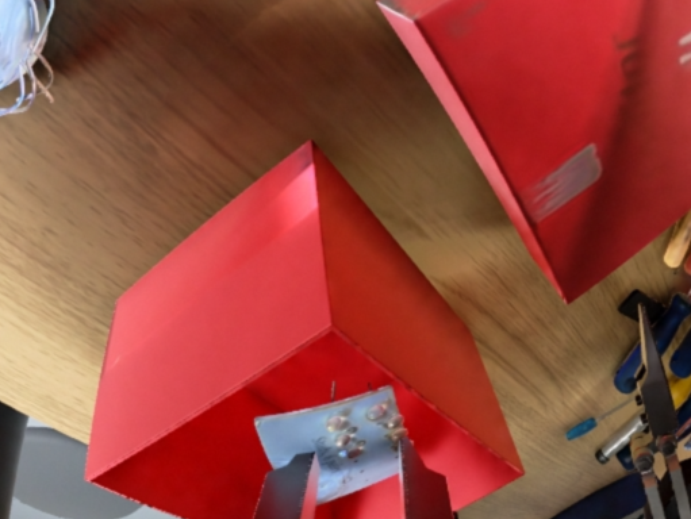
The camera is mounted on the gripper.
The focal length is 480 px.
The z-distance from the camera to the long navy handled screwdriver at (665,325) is 10.0 in.
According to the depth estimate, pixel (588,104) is 4.9 in from the camera.
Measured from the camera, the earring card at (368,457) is 6.5 in away.
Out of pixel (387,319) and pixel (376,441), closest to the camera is pixel (387,319).
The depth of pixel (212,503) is 5.9 in.
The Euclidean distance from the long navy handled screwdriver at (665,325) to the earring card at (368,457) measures 8.5 in.
